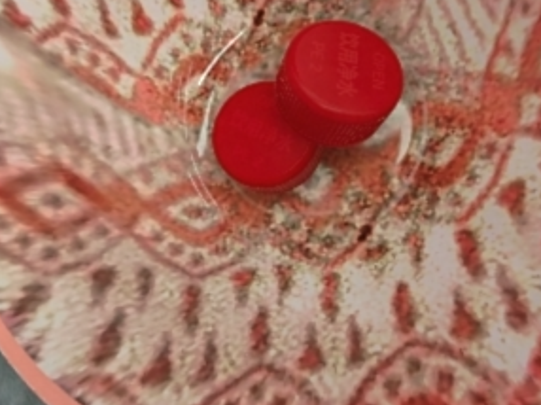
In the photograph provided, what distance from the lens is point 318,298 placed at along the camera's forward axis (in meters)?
0.08

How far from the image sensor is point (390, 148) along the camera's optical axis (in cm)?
8.9

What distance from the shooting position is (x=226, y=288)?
8.1cm

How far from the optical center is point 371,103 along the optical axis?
0.07m

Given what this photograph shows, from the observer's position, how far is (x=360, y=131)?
0.253 feet

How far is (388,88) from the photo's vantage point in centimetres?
7.5

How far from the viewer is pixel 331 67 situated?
74 mm

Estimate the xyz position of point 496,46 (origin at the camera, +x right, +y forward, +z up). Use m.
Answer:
(0.047, 0.070, 0.034)

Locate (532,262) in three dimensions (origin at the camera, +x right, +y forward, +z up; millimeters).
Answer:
(37, 52, -7)

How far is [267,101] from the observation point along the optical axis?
0.09 metres

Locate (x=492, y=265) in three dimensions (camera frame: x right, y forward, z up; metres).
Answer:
(0.035, 0.059, -0.009)

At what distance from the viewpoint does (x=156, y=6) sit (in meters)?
0.09
